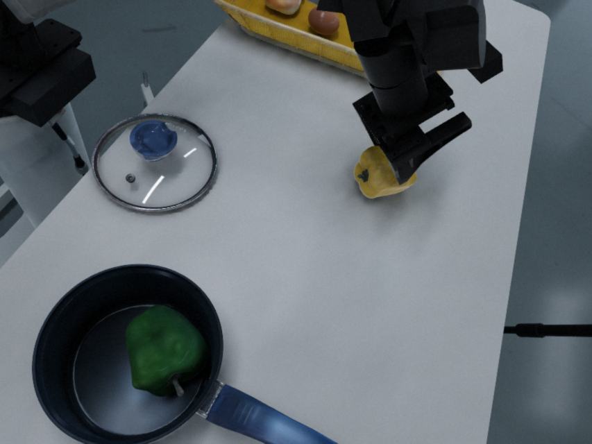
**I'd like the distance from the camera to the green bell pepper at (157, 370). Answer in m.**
About 0.410 m from the camera.

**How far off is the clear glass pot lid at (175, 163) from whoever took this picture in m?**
Approximately 0.594 m.

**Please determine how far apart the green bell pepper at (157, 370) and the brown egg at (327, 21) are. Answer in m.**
Around 0.650 m, point to point.

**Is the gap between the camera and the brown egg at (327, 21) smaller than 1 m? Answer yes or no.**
yes

